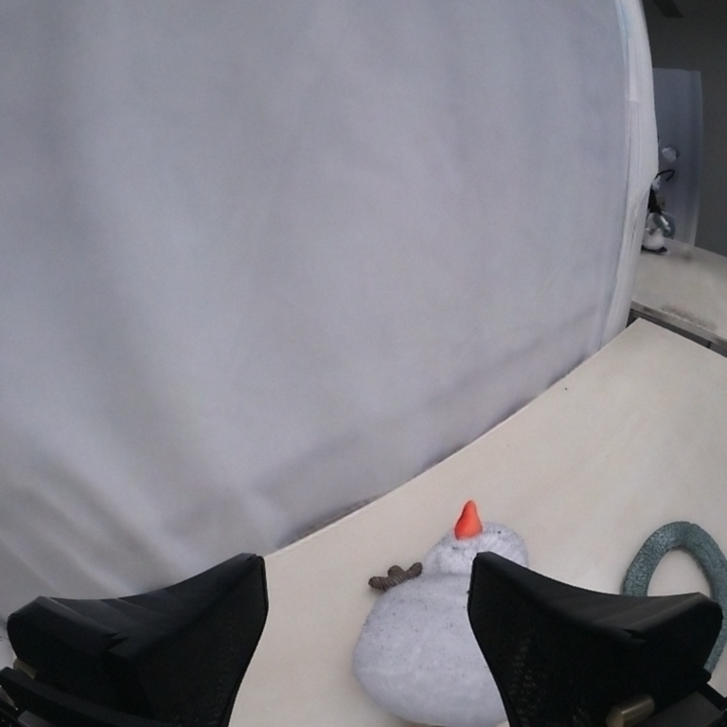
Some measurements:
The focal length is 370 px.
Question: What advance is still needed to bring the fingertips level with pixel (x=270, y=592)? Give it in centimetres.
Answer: Approx. 25.9 cm

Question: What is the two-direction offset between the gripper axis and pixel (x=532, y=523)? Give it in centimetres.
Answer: 20.1 cm right, 11.2 cm down

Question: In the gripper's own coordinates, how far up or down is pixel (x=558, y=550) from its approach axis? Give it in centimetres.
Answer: 13.5 cm down

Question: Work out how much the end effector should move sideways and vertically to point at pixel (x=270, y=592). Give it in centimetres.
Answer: 10.4 cm left, 17.5 cm down

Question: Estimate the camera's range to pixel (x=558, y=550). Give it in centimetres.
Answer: Approx. 33.9 cm

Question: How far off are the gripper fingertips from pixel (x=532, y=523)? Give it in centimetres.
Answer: Approx. 37.1 cm

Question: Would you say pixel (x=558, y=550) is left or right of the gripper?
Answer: Right

